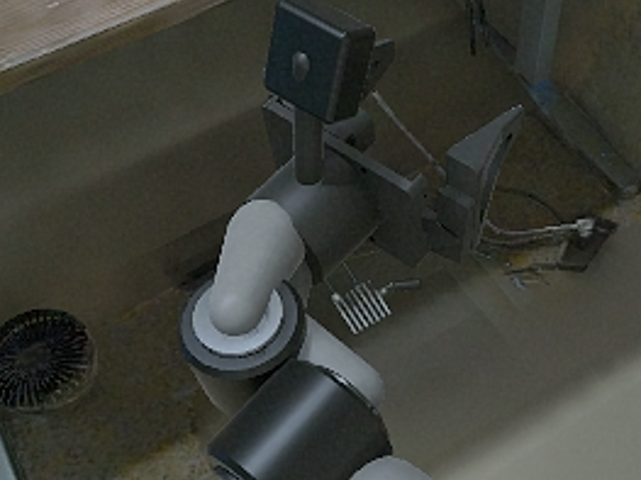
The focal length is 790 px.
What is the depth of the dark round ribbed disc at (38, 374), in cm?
154.3
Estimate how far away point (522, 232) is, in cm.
160.5
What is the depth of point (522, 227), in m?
1.688
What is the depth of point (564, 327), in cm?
155.9
